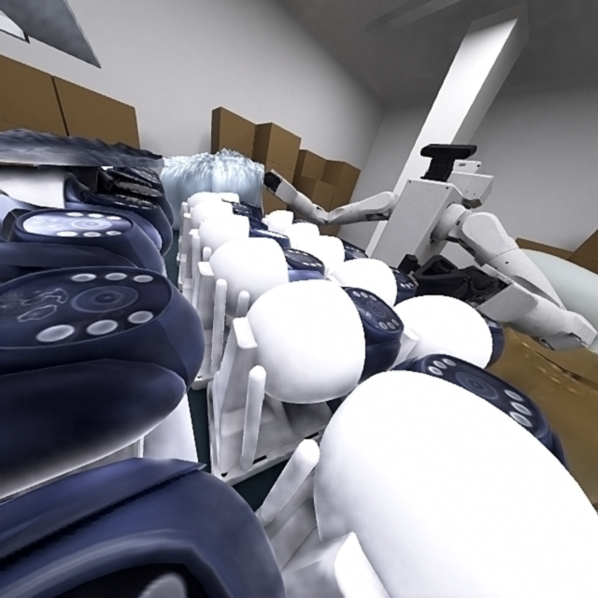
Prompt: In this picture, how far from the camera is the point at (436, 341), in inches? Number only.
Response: 7.8

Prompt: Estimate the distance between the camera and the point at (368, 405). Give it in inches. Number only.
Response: 3.9

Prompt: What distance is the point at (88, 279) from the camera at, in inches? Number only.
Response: 4.0

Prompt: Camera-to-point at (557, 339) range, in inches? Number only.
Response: 21.1

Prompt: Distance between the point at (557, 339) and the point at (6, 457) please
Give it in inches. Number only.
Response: 38.4

